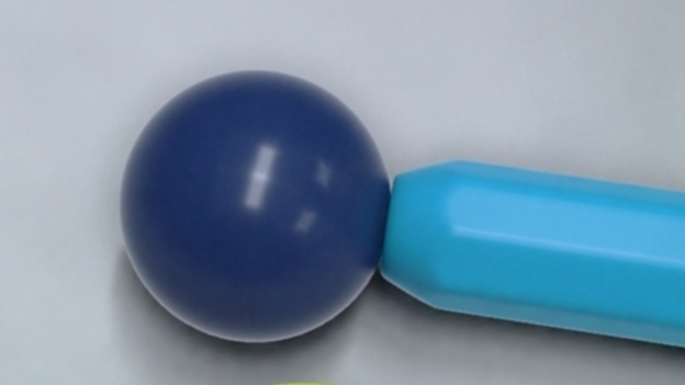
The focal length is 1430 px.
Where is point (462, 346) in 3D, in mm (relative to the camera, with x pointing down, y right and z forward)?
(21, 16, 194)

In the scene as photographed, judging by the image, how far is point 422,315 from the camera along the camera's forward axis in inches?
7.72

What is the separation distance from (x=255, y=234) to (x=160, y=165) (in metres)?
0.015

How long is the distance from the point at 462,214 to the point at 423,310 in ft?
0.087

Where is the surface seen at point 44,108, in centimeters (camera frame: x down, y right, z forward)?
(-1.2, -4.4, 21.0)

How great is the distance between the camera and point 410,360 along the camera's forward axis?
19.3 centimetres

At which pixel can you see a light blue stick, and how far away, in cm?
(449, 249), 17.3 cm

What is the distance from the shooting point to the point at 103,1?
21.9cm

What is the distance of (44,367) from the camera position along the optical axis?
0.191m

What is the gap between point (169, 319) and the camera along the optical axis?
0.195 metres

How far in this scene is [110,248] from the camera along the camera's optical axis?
0.656 feet

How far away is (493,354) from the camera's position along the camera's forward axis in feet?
0.635

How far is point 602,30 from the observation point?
0.218 m

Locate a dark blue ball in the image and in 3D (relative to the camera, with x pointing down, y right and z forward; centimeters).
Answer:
(266, 191), at (0.0, -0.9, 16.6)
